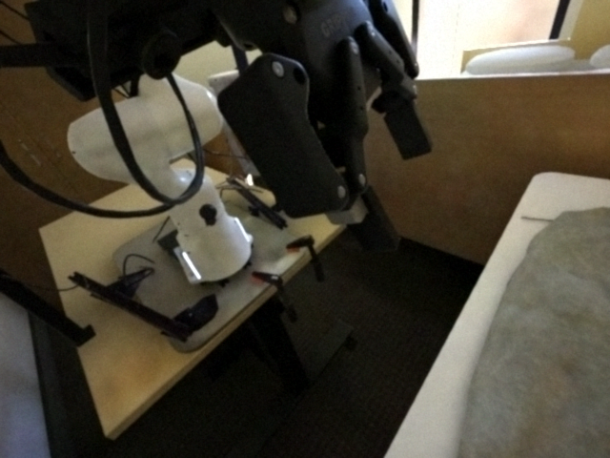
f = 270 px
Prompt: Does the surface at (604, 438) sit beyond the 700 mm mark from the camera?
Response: no

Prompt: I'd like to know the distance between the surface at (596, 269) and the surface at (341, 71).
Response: Around 611 mm, point to point.

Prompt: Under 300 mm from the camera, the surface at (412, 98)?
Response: yes

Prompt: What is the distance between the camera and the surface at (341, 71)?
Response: Its depth is about 116 mm.

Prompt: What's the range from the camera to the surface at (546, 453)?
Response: It's about 308 mm away.

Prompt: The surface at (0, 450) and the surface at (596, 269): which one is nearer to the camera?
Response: It's the surface at (596, 269).

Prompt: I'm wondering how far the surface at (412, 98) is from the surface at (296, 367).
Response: About 983 mm apart.

